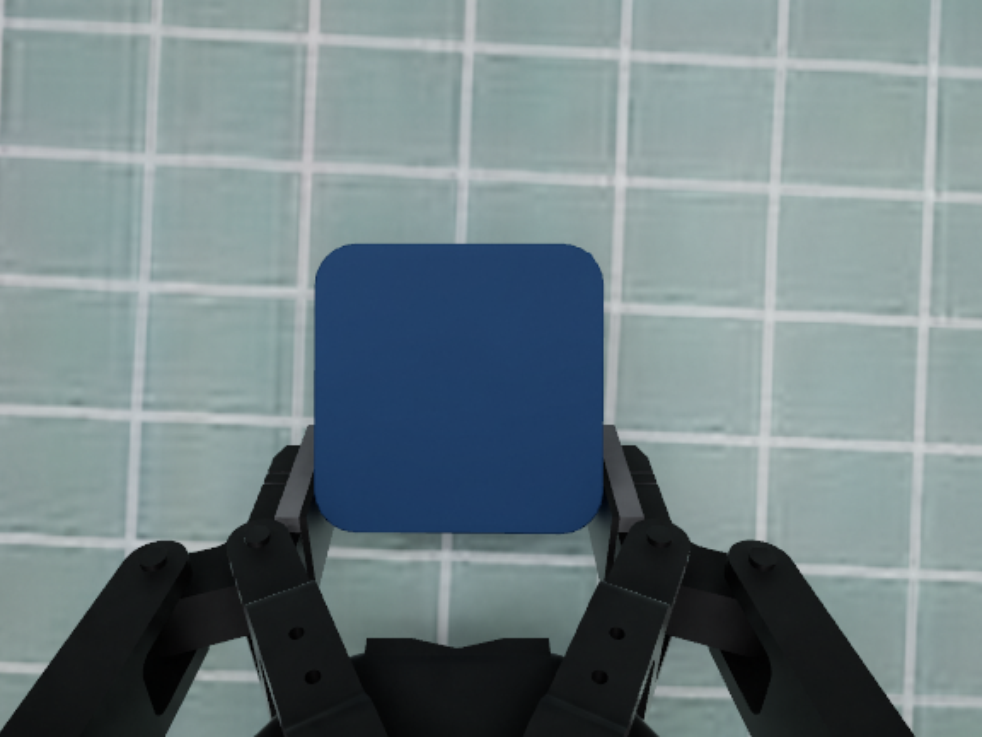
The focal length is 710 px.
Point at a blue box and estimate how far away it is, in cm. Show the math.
Position in the image: (415, 336)
Endpoints: (314, 388), (603, 388)
Size in pixels = 603 - 314 = 289 px
True size ≈ 6.1 cm
Distance from the camera = focal length * true size / size in pixels = 710 * 6.1 / 289 = 15.0 cm
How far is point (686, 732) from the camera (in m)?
0.219
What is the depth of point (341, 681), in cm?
10.6
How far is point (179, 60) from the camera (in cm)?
21.7
